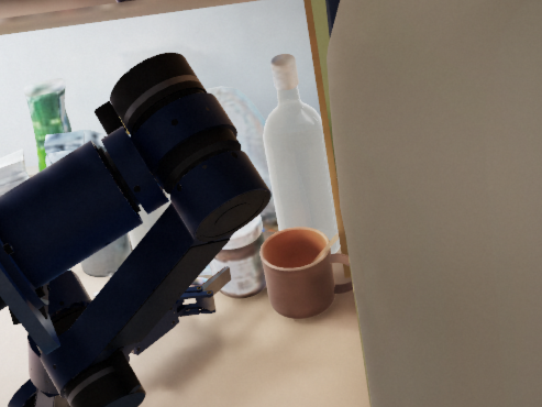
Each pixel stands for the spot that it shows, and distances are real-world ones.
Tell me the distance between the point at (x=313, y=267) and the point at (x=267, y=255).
9 cm
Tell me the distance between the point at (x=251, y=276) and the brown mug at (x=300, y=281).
10 cm
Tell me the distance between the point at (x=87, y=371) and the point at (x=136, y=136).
27 cm
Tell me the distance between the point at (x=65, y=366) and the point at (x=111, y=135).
27 cm
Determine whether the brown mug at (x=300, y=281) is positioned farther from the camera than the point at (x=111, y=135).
yes
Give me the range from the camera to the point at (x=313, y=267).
222 cm
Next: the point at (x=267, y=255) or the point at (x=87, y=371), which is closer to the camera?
the point at (x=87, y=371)
